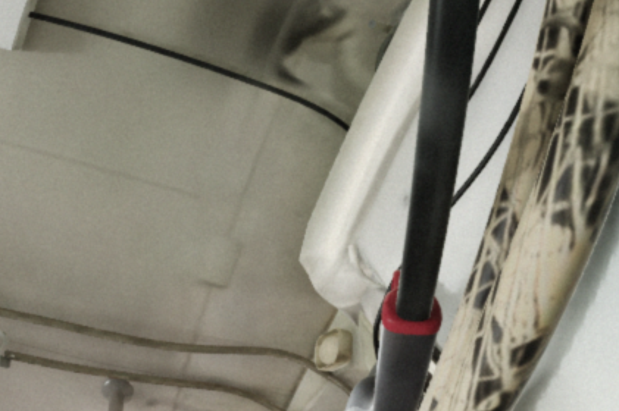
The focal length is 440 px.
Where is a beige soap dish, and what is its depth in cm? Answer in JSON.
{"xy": [346, 357], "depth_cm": 65.0}
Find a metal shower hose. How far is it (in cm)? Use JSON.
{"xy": [305, 363], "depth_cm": 69.1}
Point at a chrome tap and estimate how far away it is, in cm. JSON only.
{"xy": [109, 391], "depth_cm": 64.3}
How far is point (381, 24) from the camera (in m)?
0.467
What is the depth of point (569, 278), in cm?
21.1
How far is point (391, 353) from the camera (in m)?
0.299
